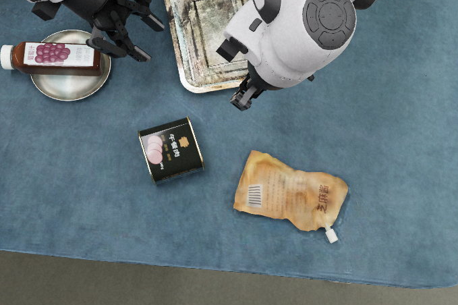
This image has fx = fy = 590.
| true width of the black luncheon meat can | 8.9 centimetres |
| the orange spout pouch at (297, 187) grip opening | 9.3 centimetres |
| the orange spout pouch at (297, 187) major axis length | 18.5 centimetres |
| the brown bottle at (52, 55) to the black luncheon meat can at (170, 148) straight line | 26.8 centimetres |
